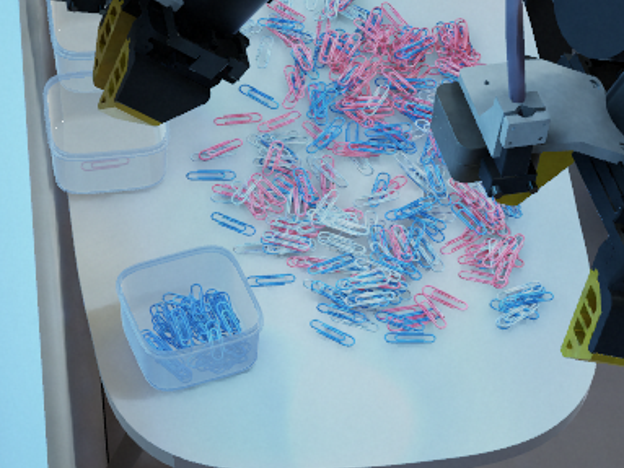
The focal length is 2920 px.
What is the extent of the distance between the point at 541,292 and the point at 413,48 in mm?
218

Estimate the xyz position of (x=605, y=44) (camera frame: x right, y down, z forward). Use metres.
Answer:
(0.122, -0.078, 1.209)

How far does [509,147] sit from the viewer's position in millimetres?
1252

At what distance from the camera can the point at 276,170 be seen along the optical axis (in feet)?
6.05

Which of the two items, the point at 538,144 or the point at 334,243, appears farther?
the point at 334,243

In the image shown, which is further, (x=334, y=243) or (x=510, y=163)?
(x=334, y=243)

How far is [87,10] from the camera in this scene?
67.59 inches

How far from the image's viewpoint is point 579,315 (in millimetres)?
1314

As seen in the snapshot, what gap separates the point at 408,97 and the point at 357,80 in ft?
0.12

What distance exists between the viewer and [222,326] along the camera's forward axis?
174.2 cm

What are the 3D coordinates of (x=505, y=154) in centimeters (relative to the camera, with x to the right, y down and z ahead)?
(8.4, -3.4, 126.0)

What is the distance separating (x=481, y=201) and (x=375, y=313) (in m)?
0.11

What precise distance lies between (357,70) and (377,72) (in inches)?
0.55

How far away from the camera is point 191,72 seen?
1.76 m

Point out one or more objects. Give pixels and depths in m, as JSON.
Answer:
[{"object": "clear container", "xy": [171, 276], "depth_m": 1.755}]

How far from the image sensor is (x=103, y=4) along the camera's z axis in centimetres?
171.5

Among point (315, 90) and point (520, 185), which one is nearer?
point (520, 185)

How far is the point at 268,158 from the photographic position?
184.4 centimetres
